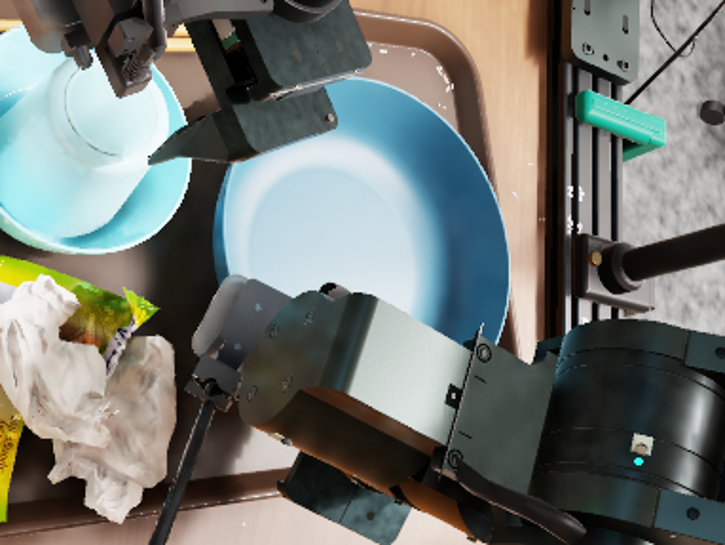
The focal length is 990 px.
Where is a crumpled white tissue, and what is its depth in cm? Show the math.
Location: (31, 342)
Edges: (14, 292), (91, 445)
Size in the image = √((91 − 14)² + (445 − 292)²) = 171 px
Actual size ≈ 8.1 cm
Distance = focal length × actual size / size in the image = 990 × 8.1 / 171 = 46.9 cm
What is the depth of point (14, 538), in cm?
49.3
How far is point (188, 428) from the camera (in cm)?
54.5
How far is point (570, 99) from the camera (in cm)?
71.9
